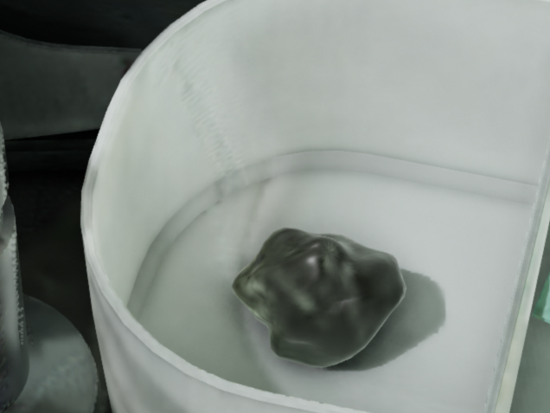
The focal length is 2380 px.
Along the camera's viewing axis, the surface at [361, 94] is 19.7 inches out.
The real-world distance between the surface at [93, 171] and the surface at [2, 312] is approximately 1.2 inches.
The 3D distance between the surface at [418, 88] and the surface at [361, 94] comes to 0.5 inches.
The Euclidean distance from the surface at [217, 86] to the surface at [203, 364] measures 2.2 inches.
